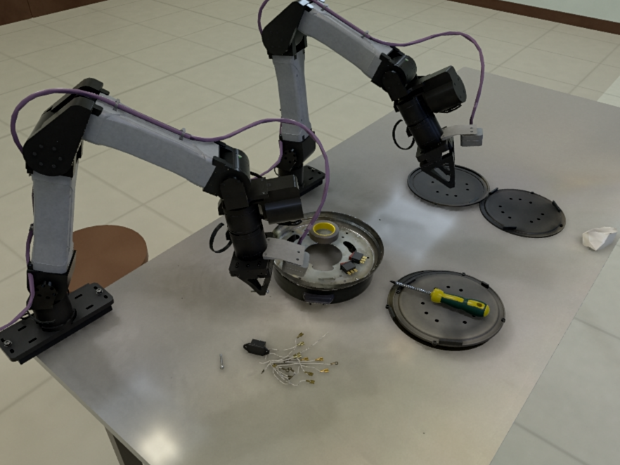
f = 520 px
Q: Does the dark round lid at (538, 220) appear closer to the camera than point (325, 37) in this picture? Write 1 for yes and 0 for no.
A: 0
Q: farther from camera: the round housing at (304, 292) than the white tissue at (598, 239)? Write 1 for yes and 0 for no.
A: 0
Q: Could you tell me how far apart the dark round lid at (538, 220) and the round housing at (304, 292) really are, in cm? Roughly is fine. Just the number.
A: 63
